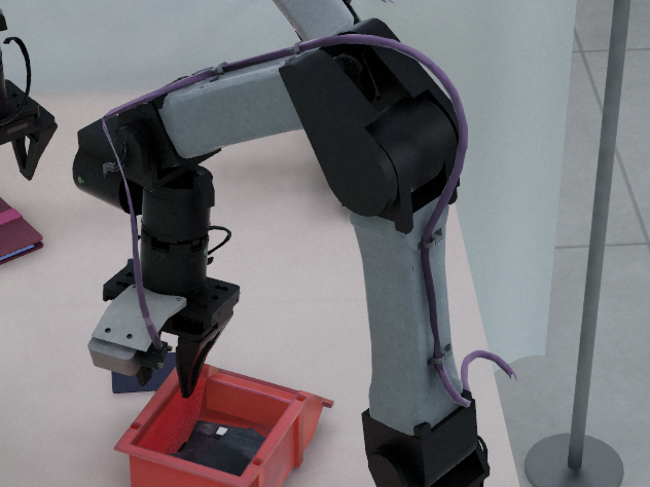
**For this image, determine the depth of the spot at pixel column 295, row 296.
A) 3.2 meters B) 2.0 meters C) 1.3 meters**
B

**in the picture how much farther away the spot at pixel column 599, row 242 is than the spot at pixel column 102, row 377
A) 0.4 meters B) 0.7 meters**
B

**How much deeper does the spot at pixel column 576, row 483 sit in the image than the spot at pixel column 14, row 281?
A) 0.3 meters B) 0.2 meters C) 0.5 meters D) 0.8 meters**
D

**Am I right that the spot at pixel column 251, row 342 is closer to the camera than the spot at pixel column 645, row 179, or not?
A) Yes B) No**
A

